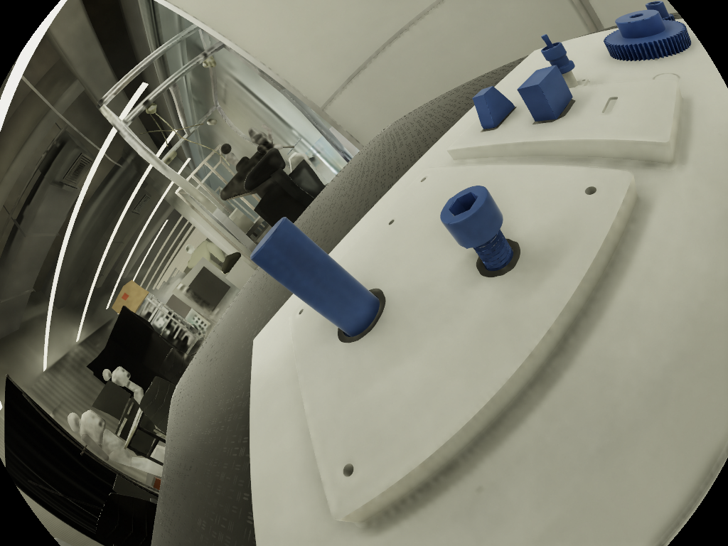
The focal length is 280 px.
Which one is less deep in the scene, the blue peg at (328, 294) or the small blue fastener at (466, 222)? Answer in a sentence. Between the blue peg at (328, 294) and the small blue fastener at (466, 222), the one that comes first in depth is the small blue fastener.
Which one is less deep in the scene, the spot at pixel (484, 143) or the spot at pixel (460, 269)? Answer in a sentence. Between the spot at pixel (484, 143) and the spot at pixel (460, 269), the one that comes first in depth is the spot at pixel (460, 269).
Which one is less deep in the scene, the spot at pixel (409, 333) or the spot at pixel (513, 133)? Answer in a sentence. Between the spot at pixel (409, 333) and the spot at pixel (513, 133), the one that comes first in depth is the spot at pixel (409, 333).
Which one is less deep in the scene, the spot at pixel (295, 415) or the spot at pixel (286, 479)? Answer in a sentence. Between the spot at pixel (295, 415) and the spot at pixel (286, 479), the one that comes first in depth is the spot at pixel (286, 479).
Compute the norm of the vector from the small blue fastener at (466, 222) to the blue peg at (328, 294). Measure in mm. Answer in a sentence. The estimated distance from the blue peg at (328, 294) to the small blue fastener at (466, 222) is 44 millimeters.
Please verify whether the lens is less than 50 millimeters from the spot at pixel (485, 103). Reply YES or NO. NO.
